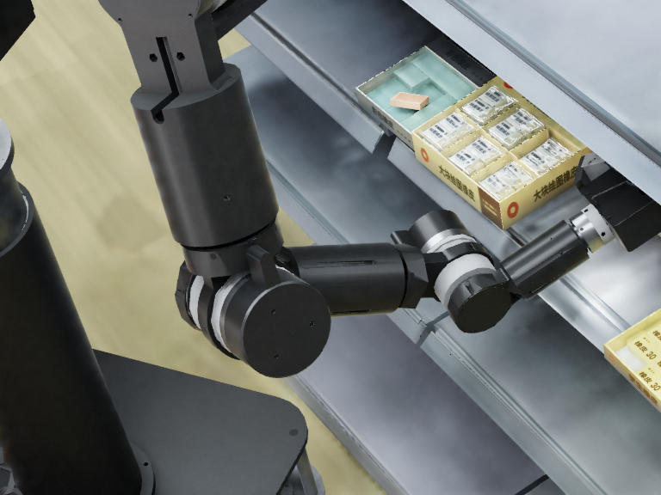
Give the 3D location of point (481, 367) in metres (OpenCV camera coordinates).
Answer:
(0.206, 0.164, 2.567)

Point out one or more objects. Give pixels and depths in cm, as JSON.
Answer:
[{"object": "packed white eraser", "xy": [477, 151], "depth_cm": 223.6}]

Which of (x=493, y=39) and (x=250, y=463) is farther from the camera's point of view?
(x=250, y=463)

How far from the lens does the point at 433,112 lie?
92.32 inches

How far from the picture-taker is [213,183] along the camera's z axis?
1.741 m

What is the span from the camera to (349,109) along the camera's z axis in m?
2.420

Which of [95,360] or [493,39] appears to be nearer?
[493,39]

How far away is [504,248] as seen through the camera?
2.215m

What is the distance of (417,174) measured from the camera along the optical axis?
91.76 inches

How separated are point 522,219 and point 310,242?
1.369m

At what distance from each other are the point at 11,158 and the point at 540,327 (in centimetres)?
80.0

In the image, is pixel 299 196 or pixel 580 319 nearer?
pixel 580 319

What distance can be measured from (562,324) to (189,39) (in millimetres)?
1040

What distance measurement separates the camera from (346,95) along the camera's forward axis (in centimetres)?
243.3

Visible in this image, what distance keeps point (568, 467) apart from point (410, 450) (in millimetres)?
698

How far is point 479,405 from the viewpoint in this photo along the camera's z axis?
2.549m

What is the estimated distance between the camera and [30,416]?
2.441 m

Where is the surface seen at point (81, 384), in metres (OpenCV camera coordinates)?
(-0.327, 0.180, 2.461)
